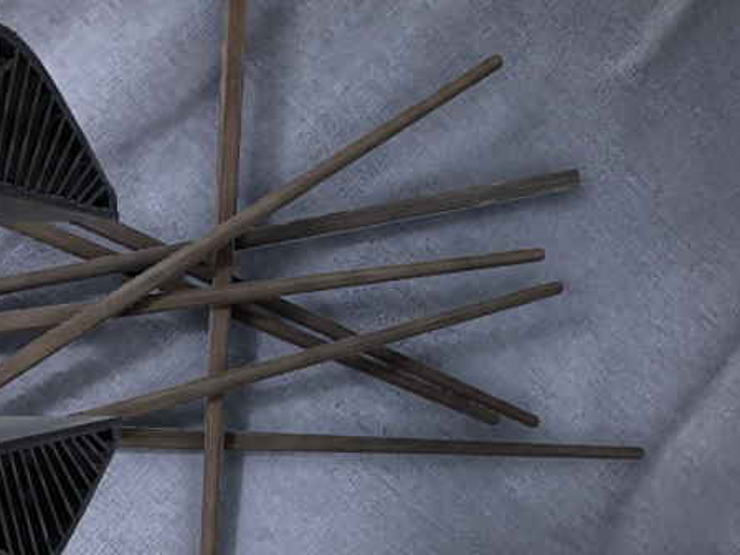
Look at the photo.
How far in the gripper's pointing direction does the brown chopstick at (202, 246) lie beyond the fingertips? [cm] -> Looks like 11.3 cm.
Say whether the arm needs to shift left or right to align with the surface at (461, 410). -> My answer: right.
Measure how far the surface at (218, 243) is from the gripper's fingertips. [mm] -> roughly 119 mm
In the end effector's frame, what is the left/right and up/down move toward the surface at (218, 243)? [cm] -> The alignment correction needed for the surface at (218, 243) in the gripper's frame is 0.9 cm left and 2.8 cm up.
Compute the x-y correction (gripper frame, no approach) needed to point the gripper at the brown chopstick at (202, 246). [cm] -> The gripper should go 1.3 cm left and 2.7 cm up.
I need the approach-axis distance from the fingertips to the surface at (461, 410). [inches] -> Estimated 6.7 in.
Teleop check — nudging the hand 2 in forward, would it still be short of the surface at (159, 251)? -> yep
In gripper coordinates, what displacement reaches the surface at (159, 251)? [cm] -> The TCP reaches the surface at (159, 251) after a tool-frame translation of 3.0 cm left, 2.6 cm up and 12.2 cm forward.
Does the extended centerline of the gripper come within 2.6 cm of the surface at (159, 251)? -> nope
